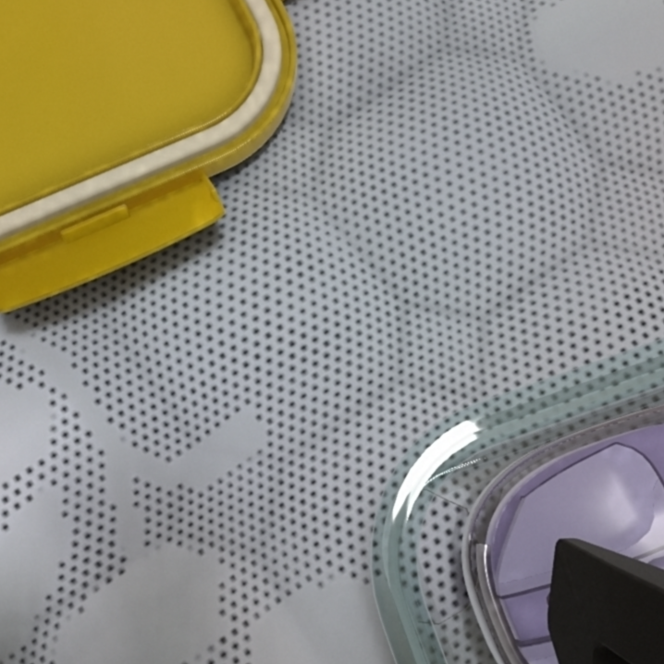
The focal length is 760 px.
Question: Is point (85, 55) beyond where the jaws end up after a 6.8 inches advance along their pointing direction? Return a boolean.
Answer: False

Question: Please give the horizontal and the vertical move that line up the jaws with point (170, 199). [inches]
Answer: 0.9 inches left, 1.5 inches up

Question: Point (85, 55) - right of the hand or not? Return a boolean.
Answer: False

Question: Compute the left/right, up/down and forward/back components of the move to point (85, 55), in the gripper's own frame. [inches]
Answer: 1.9 inches left, 3.0 inches up, 5.4 inches forward

